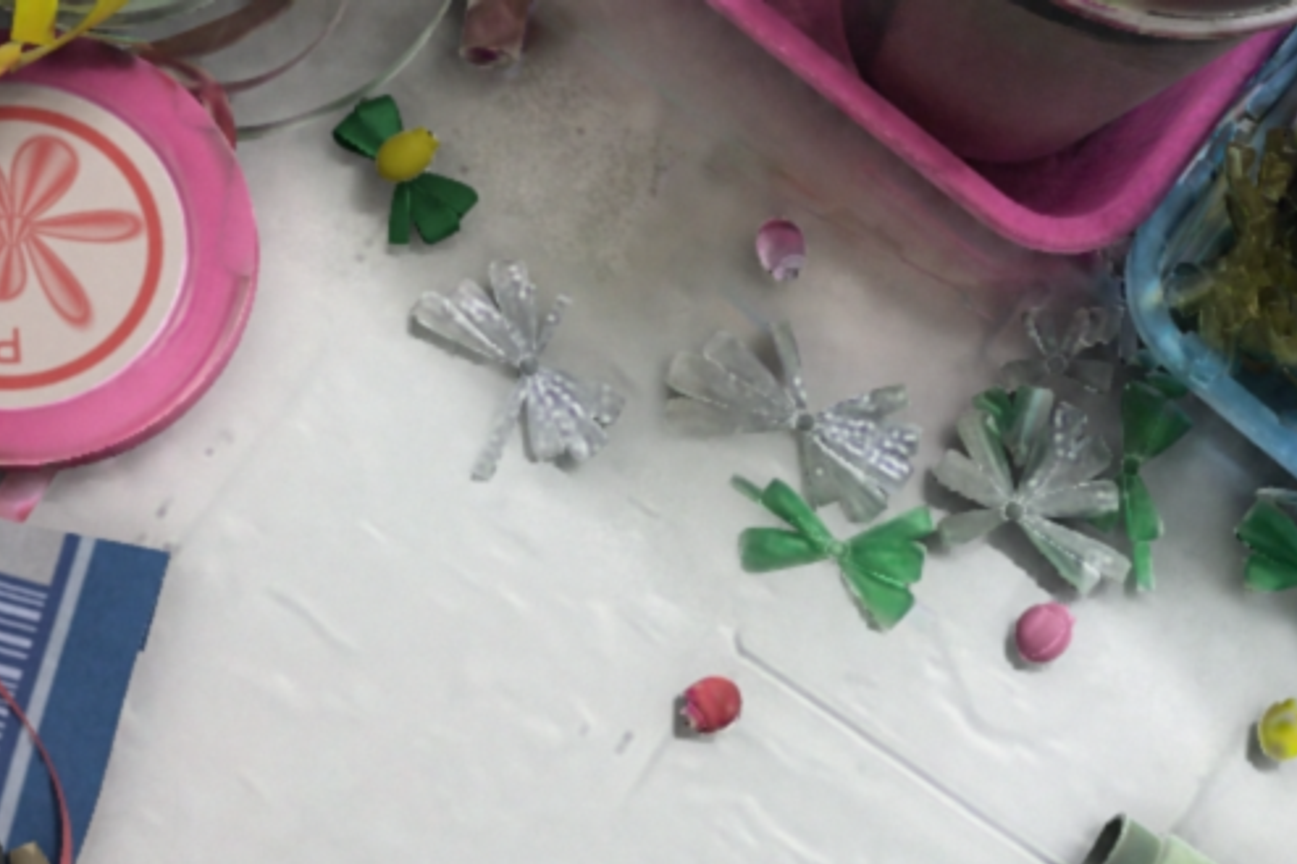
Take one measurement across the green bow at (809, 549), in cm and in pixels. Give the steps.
Physical size: about 3.0 cm
Opposite edges: (738, 535), (921, 571)
Apparent size = sqrt((921 - 738)^2 + (571 - 535)^2) = 187 px
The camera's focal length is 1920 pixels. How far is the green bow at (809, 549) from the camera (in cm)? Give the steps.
Distance = focal length * physical size / apparent size = 1920 * 3.0 / 187 = 30.8 cm
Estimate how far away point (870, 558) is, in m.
0.313
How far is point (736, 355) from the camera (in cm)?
31.2
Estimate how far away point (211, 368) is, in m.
0.292
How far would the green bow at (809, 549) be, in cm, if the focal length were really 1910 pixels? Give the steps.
Distance = focal length * physical size / apparent size = 1910 * 3.0 / 187 = 30.6 cm
